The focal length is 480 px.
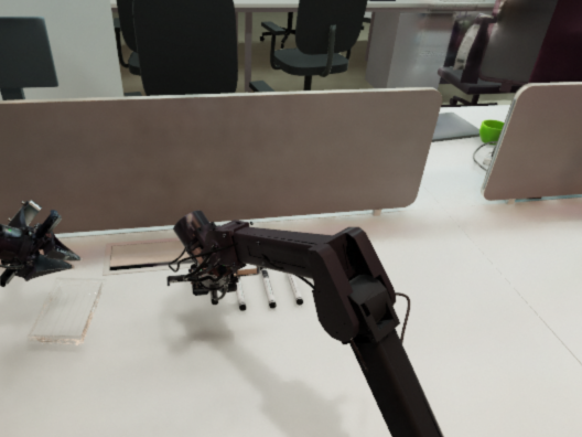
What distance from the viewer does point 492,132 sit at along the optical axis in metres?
1.70

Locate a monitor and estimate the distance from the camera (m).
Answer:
[22,43], 1.388 m

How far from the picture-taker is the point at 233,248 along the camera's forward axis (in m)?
0.71

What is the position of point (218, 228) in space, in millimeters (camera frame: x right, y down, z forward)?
(-110, 16, 729)

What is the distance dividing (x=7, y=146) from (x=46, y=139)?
0.08m

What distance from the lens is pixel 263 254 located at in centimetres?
66.8

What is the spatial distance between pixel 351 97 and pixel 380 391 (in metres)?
0.70

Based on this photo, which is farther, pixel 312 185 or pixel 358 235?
pixel 312 185

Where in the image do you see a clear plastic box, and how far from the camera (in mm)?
(72,296), 976 mm

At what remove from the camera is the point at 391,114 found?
3.763 ft

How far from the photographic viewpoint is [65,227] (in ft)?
3.65

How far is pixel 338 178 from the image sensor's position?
3.981ft

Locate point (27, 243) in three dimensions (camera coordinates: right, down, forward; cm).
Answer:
(-43.8, 4.1, 77.7)

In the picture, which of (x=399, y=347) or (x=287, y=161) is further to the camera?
(x=287, y=161)

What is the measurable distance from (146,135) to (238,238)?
1.506 ft

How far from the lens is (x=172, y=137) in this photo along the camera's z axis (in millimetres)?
1051

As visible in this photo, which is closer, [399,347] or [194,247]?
[399,347]

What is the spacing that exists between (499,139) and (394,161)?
29.0cm

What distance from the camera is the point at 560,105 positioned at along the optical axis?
49.13 inches
